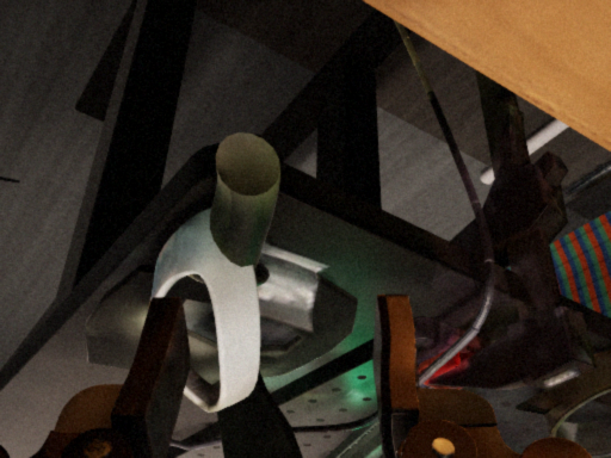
Would the gripper have to move left or right to meet the point at (440, 25)?
[a] right
[b] left
-> a
Determine whether the point at (592, 60) is positioned to the right of the gripper in the frame.
[a] Yes
[b] No
-> a
Quick one: fingertip distance to the point at (238, 177)?
[a] 7 inches
[b] 2 inches
[c] 1 inch
[d] 4 inches
-> d
What is the depth value of the point at (440, 25)?
[a] 4 inches
[b] 8 inches
[c] 16 inches
-> b
